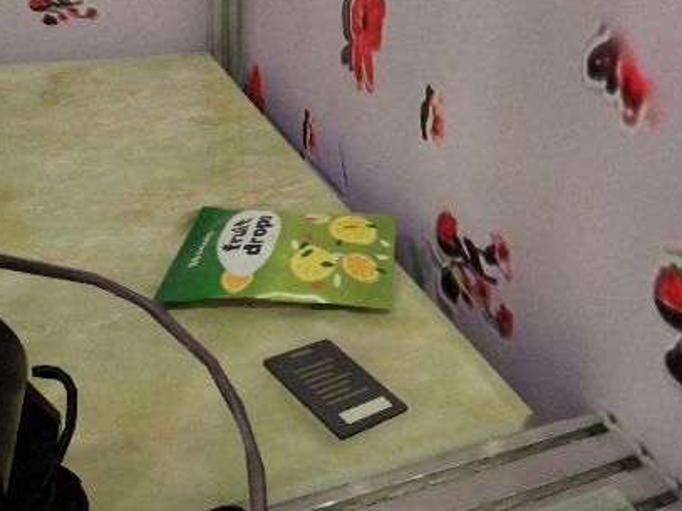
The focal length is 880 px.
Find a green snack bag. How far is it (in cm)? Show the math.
Pixel: (364, 278)
Edge pixels: (177, 253), (393, 261)
Span in the image = √((393 - 177)² + (261 - 253)²) = 216 px
Actual span ≈ 15.3 cm
Distance from the camera = focal length × actual span / span in the image = 880 × 15.3 / 216 = 62.3 cm
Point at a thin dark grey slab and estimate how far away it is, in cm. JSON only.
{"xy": [324, 367], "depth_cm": 53.0}
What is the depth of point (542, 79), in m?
0.55
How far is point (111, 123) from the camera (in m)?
0.84
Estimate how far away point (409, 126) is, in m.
0.71
